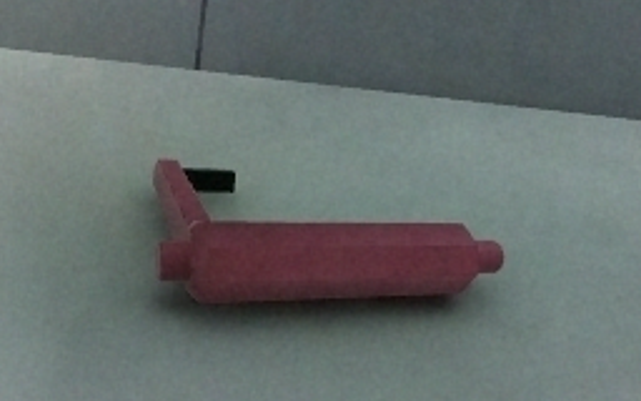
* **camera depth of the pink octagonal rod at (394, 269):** 79 millimetres
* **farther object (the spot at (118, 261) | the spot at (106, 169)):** The spot at (106, 169)
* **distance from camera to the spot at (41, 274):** 69 millimetres
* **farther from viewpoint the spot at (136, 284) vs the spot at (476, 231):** The spot at (476, 231)
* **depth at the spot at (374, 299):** 86 millimetres
